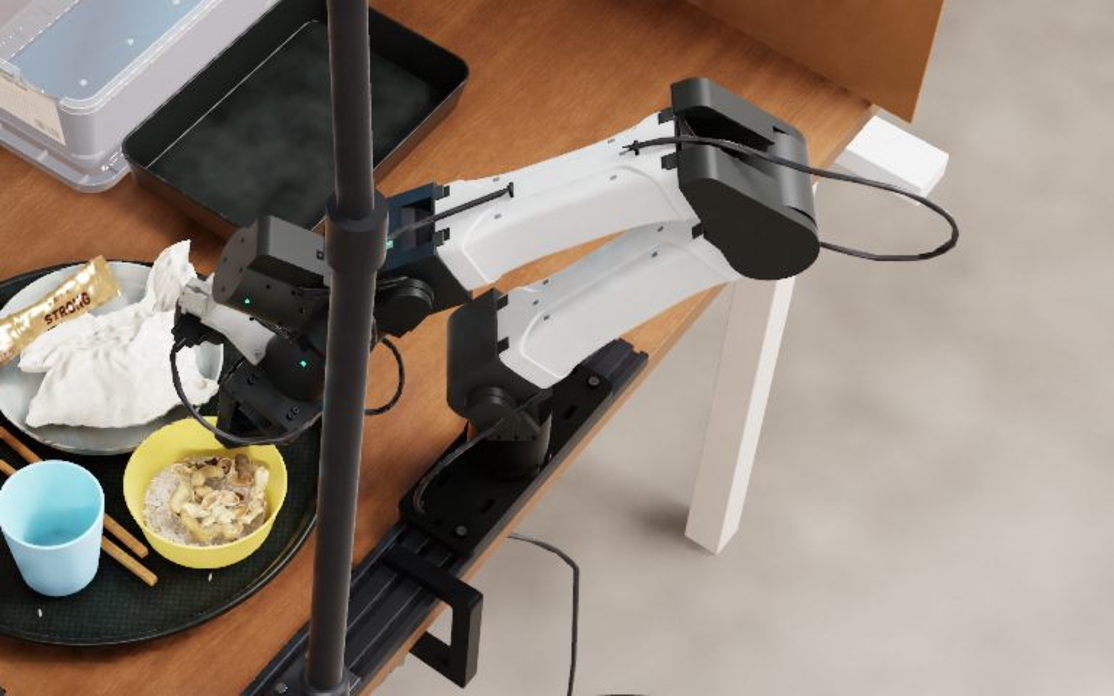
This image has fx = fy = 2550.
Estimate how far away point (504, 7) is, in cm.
228.7
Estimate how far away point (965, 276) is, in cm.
309.6
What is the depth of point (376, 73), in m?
2.224
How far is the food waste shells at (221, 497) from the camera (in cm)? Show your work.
Real span ≈ 7.2 cm
Endpoints: (168, 501), (265, 495)
Span in the image = √((265 - 168)² + (501 - 495)²) = 97 px
Distance from the camera = focal length · real span / span in the image = 2550 · 7.2 / 97 = 189.3 cm
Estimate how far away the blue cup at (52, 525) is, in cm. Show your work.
Real span ≈ 10.2 cm
Endpoints: (52, 460), (52, 595)
Span in the image = 595 - 460 = 135 px
Distance from the camera = focal length · real span / span in the image = 2550 · 10.2 / 135 = 192.7 cm
